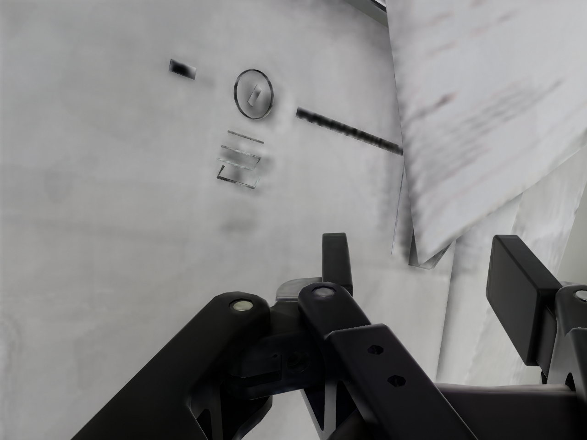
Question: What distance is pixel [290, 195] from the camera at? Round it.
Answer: 23 cm.

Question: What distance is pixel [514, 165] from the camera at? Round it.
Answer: 28 cm.

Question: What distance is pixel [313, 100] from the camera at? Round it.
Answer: 23 cm.

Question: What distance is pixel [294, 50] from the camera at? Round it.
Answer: 22 cm.

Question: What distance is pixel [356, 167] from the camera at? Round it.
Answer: 25 cm.

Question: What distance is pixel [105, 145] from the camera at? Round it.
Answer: 17 cm.

